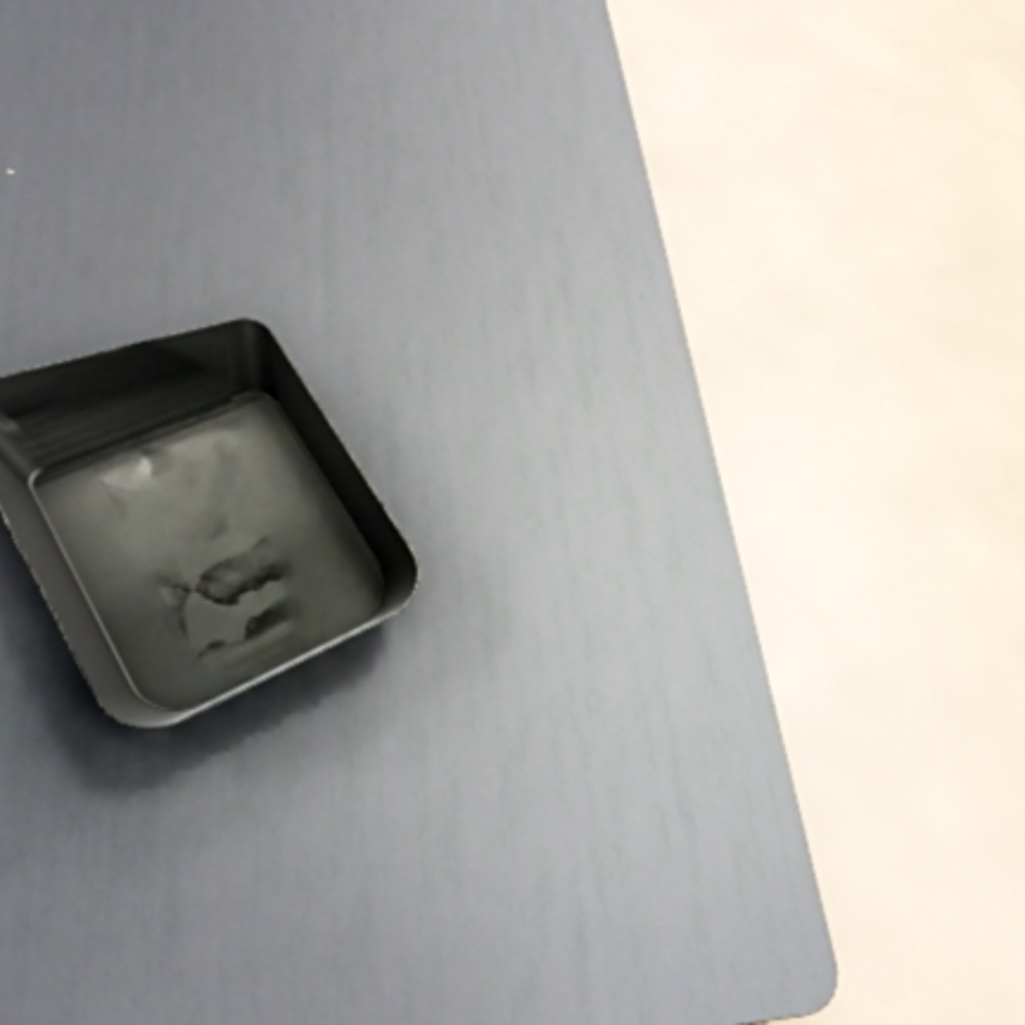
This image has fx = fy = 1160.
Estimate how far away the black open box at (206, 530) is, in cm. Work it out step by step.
Physical size: about 13.8 cm
Opposite edges: (114, 349), (279, 673)
Size in the image = sqrt((279 - 114)^2 + (673 - 349)^2) = 364 px
Depth = focal length * physical size / size in the image = 1160 * 13.8 / 364 = 44.0 cm
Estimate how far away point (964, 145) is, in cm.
62.5
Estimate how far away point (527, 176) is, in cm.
55.8
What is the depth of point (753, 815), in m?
0.42
